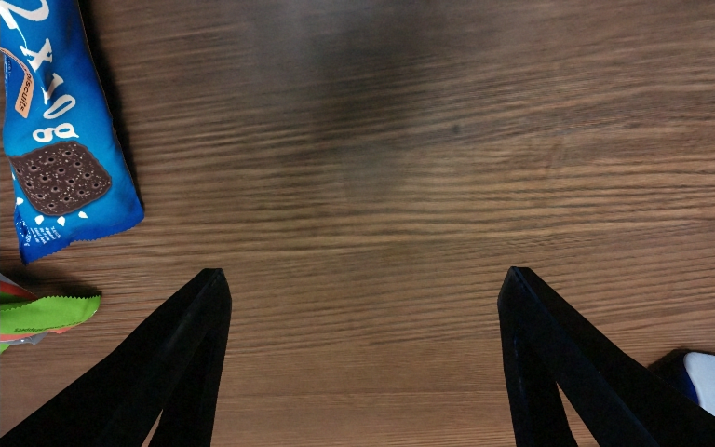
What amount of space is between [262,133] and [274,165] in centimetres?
2.0

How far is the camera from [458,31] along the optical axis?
0.635ft

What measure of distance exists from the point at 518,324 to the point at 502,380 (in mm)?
350

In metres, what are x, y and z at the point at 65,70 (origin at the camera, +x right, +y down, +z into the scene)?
(-0.111, -0.058, 0.180)

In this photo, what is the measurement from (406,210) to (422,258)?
0.145 feet

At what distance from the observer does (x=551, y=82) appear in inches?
8.26

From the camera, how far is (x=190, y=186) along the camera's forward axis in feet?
0.844

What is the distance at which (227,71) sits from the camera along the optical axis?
0.681 feet

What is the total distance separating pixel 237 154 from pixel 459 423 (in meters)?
0.391

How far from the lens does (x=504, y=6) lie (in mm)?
186

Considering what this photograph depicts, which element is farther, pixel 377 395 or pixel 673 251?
pixel 377 395

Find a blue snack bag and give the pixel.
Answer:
(53, 167)

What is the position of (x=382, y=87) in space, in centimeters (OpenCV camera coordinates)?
(1.1, -6.1, 21.2)

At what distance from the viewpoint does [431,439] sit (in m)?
0.531

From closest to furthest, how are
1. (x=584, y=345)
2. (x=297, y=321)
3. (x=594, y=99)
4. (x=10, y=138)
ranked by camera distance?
(x=584, y=345) → (x=10, y=138) → (x=594, y=99) → (x=297, y=321)

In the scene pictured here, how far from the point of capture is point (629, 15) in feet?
0.617

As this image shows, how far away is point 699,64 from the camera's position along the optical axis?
0.203 meters

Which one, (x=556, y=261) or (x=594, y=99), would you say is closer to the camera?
(x=594, y=99)
